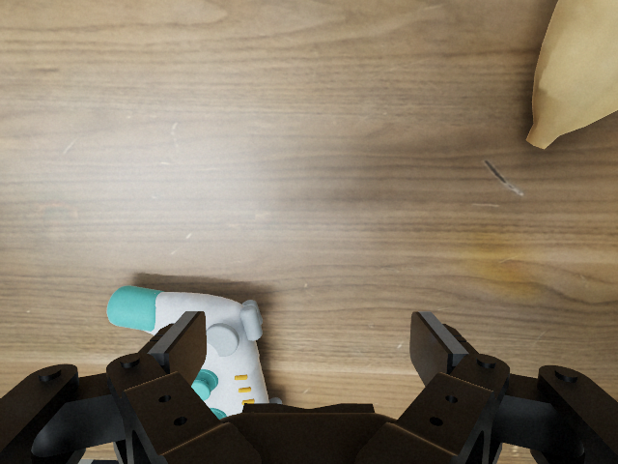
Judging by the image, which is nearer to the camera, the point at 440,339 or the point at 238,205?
the point at 440,339

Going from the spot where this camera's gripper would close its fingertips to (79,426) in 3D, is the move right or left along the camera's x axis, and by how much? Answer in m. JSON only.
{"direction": "left", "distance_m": 0.060}

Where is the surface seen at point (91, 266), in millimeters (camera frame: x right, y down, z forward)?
(-164, 26, 260)

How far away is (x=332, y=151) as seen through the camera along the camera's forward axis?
0.233 meters

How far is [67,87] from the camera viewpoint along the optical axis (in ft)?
0.726

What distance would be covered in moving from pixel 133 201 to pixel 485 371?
236mm

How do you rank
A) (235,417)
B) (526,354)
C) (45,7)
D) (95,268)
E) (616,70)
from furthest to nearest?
(526,354), (95,268), (45,7), (616,70), (235,417)

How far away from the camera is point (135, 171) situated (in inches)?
9.36

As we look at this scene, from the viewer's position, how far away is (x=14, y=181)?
0.240 meters

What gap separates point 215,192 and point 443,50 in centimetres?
17.3

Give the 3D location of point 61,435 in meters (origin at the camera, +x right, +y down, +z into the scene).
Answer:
(-0.064, 0.052, 0.089)

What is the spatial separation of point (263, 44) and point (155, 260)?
0.550 feet

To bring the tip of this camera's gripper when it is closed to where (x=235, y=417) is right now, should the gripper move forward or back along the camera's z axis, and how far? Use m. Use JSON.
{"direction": "back", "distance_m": 0.072}

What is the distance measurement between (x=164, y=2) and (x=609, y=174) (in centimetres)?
31.0

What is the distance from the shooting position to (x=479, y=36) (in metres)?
0.211

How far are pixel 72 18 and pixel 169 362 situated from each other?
0.729 feet

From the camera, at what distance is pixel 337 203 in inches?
9.60

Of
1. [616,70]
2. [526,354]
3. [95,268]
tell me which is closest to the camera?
[616,70]

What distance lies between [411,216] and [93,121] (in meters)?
0.225

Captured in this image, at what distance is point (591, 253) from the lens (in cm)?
25.5

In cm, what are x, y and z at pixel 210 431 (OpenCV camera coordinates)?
(-1.8, 3.6, 6.2)

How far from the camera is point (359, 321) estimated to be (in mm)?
274

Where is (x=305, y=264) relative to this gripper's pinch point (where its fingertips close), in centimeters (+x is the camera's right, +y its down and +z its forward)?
(-0.2, -1.7, 10.9)

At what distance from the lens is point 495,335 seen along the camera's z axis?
10.91 inches

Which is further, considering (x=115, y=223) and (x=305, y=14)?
(x=115, y=223)

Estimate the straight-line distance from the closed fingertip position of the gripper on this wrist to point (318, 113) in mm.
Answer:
141

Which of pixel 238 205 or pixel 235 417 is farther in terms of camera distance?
pixel 238 205
